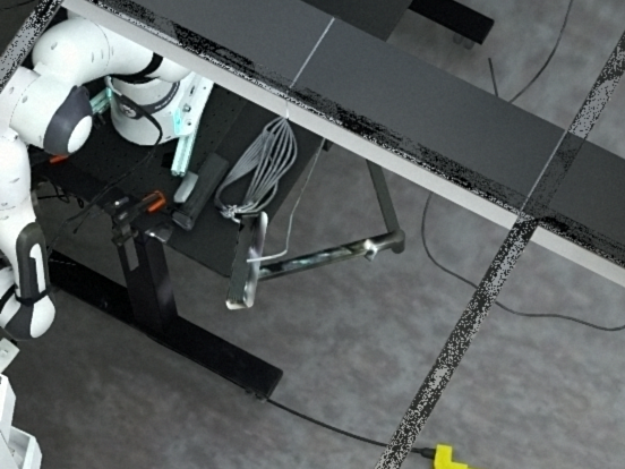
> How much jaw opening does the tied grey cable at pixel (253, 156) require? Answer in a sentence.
The real width of the tied grey cable at pixel (253, 156) is roughly 0.3 feet.
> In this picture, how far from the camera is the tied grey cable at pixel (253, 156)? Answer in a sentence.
The range from the camera to the tied grey cable at pixel (253, 156) is 16.0 feet.
